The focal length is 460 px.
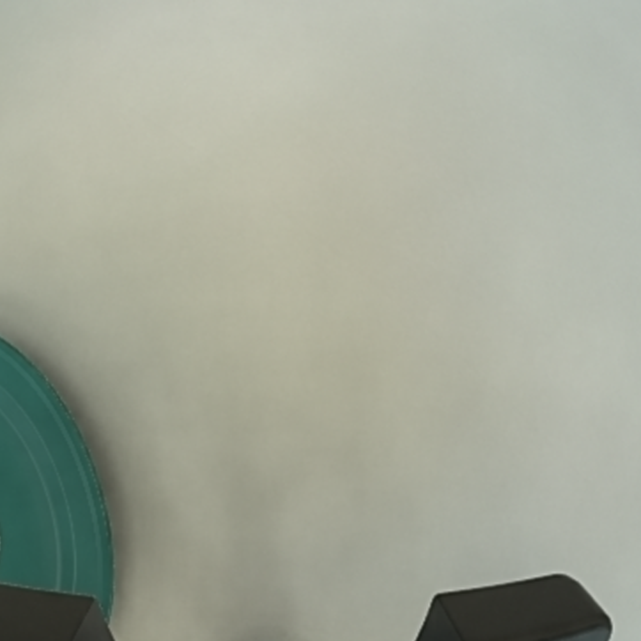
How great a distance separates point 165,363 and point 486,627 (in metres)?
0.139

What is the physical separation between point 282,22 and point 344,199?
4.11 inches

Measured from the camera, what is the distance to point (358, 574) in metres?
0.142

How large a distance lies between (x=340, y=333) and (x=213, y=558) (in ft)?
0.296

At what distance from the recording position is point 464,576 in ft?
0.472

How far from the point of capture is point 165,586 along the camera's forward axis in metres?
0.137

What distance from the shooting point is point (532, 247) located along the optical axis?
0.173 m

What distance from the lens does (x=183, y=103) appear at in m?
0.180

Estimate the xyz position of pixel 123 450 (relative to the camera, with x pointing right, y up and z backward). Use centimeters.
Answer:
(-6.9, -4.5, -14.7)

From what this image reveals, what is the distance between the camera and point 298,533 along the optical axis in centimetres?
14.4

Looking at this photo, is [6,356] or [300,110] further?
[300,110]

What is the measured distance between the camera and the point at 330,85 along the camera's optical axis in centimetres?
18.5

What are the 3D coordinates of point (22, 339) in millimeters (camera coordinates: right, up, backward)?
(-115, -4, -154)

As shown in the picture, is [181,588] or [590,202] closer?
[181,588]

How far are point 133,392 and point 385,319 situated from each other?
9.2 cm

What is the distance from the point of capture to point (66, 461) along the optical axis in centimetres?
13.2

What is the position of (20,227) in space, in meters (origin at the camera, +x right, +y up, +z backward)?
(-0.124, 0.044, -0.164)

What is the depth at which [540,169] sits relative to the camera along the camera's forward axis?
182 mm

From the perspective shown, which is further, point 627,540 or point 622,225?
point 622,225

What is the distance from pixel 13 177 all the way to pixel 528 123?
0.232 m

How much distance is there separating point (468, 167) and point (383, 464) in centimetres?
12.2
